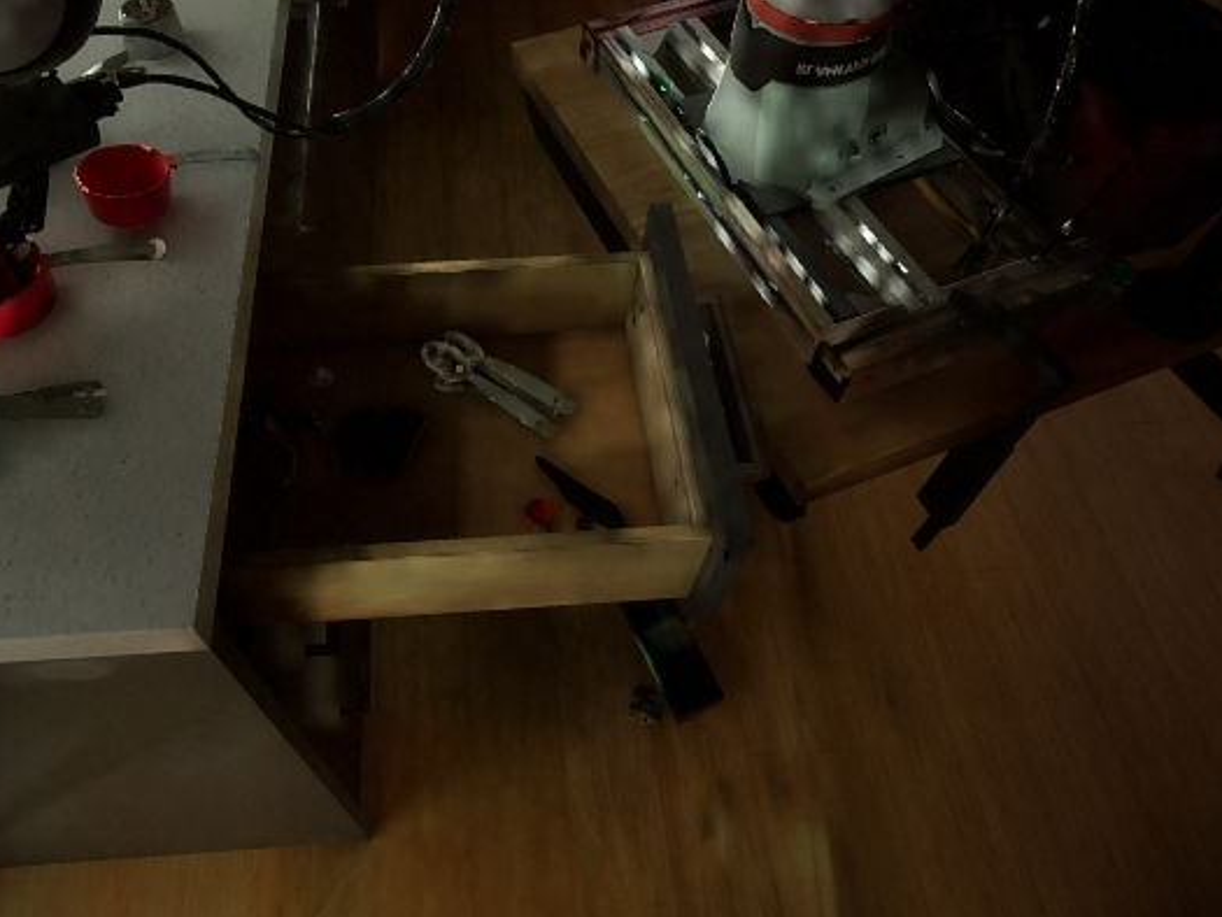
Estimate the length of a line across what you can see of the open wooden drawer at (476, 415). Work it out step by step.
Real size ≈ 40.9 cm
Edges: (260, 415), (753, 415)
Size in the image = 753 − 260 = 493 px
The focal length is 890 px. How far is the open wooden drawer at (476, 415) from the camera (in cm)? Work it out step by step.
Distance from the camera = focal length × real size ÷ size in the image = 890 × 40.9 ÷ 493 = 73.8 cm
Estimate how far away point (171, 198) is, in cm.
68.2
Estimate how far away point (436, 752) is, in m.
1.329
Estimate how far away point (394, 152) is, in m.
2.089
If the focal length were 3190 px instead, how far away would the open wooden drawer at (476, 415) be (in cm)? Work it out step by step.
Distance from the camera = focal length × real size ÷ size in the image = 3190 × 40.9 ÷ 493 = 264.6 cm
